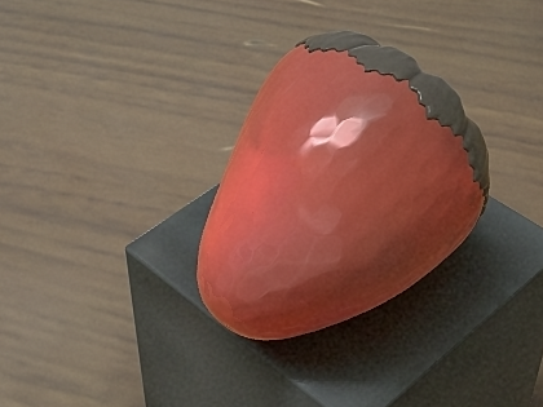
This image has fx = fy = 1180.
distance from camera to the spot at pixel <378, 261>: 160 mm
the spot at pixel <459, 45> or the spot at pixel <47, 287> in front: the spot at pixel <47, 287>
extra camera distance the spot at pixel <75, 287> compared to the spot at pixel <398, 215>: 100 mm
